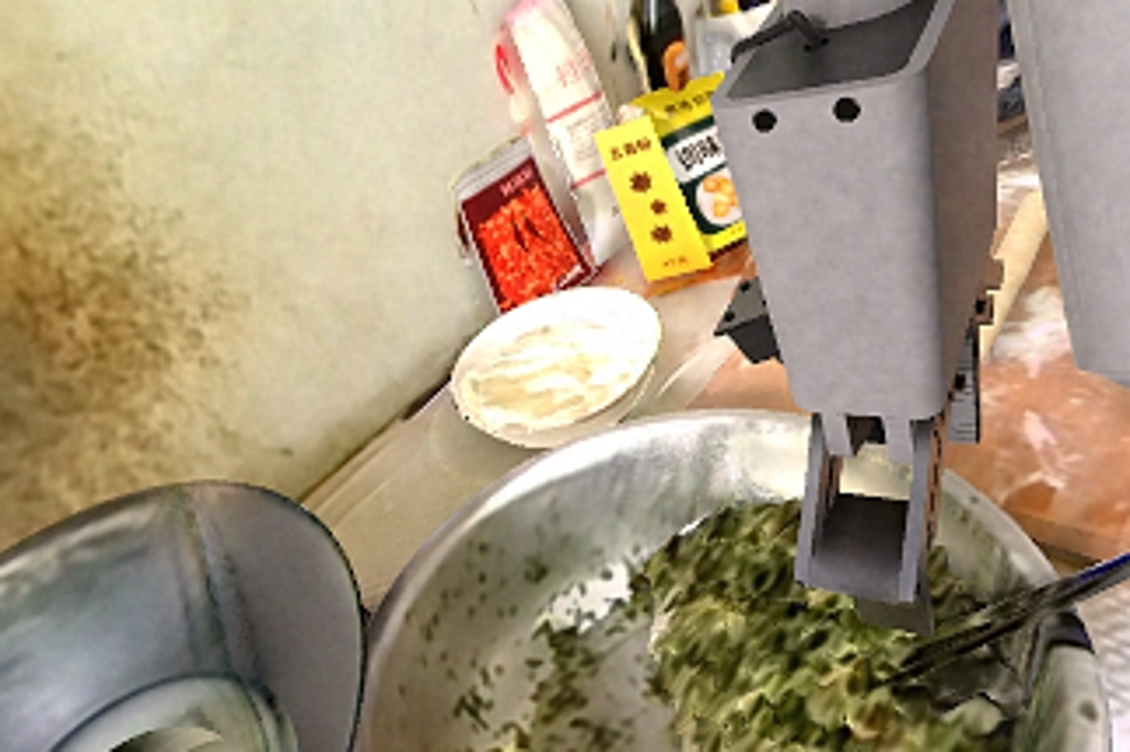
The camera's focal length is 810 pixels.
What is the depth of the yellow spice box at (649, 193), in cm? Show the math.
Physical size ≈ 14.4 cm
Edges: (624, 122), (678, 272)
Apparent size = sqrt((678 - 624)^2 + (272 - 122)^2) = 159 px
Distance = focal length * physical size / apparent size = 810 * 14.4 / 159 = 73.4 cm
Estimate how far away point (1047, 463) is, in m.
0.476
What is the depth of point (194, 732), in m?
0.459
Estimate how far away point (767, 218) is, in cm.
18.8
